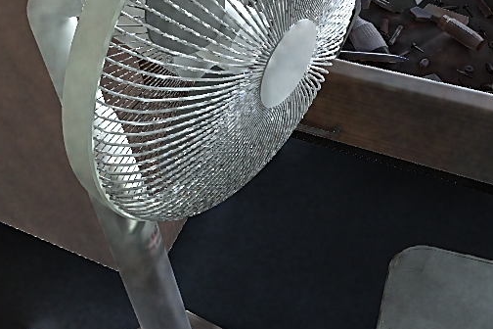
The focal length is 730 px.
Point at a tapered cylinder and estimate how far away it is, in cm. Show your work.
Location: (459, 28)
Opposite edges: (445, 22), (482, 46)
Size in pixels = sqrt((482 - 445)**2 + (46 - 22)**2) = 44 px
Physical size ~ 4.4 cm
Distance from the camera = focal length * physical size / size in pixels = 730 * 4.4 / 44 = 73.0 cm
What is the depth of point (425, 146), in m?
0.724
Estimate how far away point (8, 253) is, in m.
1.418
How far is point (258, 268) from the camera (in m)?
1.296
